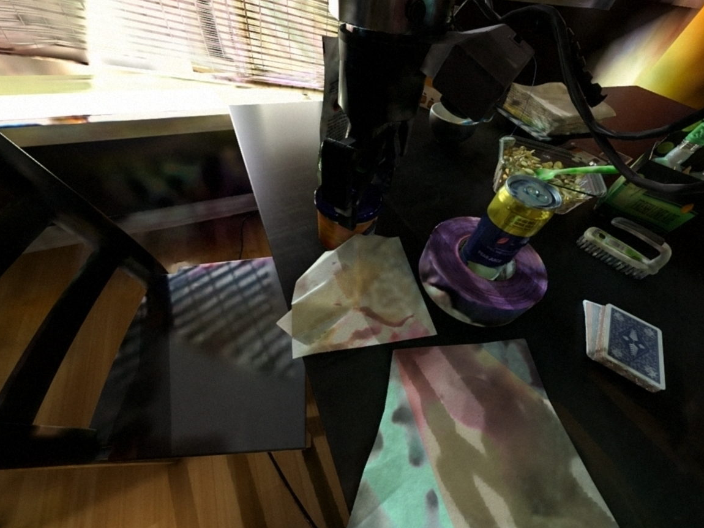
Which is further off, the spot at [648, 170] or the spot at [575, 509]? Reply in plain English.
Depth comparison of the spot at [648, 170] and the spot at [575, 509]: the farther is the spot at [648, 170].

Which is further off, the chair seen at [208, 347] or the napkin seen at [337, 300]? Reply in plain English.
Depth comparison of the chair seen at [208, 347] and the napkin seen at [337, 300]: the farther is the chair.

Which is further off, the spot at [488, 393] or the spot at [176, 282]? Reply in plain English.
Depth comparison of the spot at [488, 393] and the spot at [176, 282]: the farther is the spot at [176, 282].

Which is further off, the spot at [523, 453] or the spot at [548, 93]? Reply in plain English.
Depth comparison of the spot at [523, 453] and the spot at [548, 93]: the farther is the spot at [548, 93].

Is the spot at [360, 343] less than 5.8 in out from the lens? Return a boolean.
false

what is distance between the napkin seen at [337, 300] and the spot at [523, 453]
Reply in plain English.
Taking depth into account, the napkin seen at [337, 300] and the spot at [523, 453] are 9.3 in apart.

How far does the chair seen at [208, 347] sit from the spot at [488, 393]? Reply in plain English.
The direct distance between the spot at [488, 393] and the chair seen at [208, 347] works out to 21.5 in.

